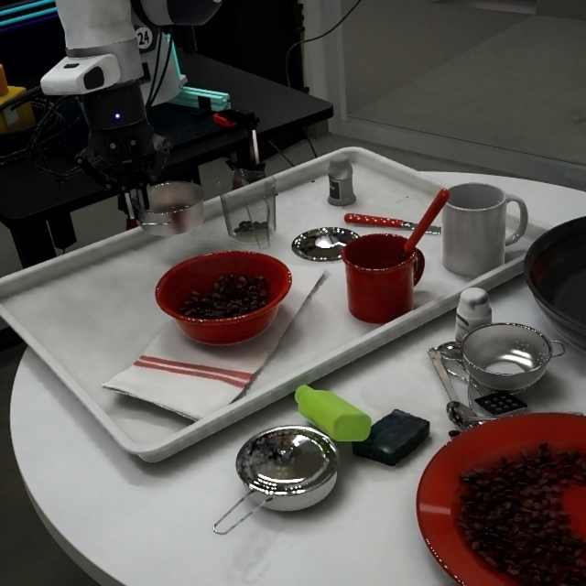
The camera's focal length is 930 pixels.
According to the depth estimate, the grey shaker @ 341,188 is 54.5 inches from the camera.
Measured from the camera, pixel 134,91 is 45.6 inches away.
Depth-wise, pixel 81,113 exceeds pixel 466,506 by 27.5 inches.
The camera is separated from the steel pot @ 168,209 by 50.8 inches.
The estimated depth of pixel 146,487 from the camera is 36.1 inches.
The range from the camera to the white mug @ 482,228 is 45.4 inches.
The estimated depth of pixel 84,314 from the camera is 47.0 inches.
